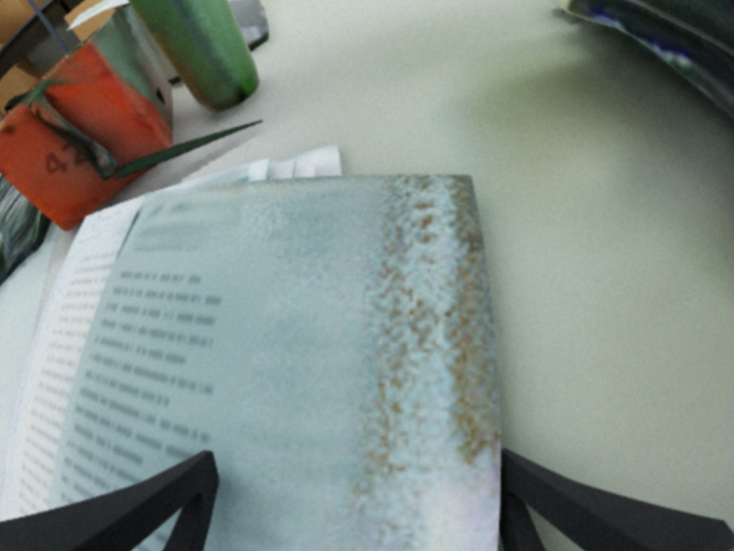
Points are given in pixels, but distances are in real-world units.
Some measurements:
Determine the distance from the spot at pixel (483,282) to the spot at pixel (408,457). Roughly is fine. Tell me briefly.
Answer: About 0.06 meters, straight-line.
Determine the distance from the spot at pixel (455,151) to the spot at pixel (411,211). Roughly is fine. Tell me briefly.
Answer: About 0.06 meters, straight-line.
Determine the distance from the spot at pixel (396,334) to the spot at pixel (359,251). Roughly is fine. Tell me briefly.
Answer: About 0.04 meters, straight-line.
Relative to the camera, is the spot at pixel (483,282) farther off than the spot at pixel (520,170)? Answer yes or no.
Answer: no
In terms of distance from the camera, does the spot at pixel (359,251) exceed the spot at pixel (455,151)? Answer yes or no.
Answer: no
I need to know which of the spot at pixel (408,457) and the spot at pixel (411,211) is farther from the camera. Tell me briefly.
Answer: Farther: the spot at pixel (411,211)
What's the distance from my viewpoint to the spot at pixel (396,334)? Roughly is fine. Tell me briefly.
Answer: Roughly 0.12 meters from the viewpoint.
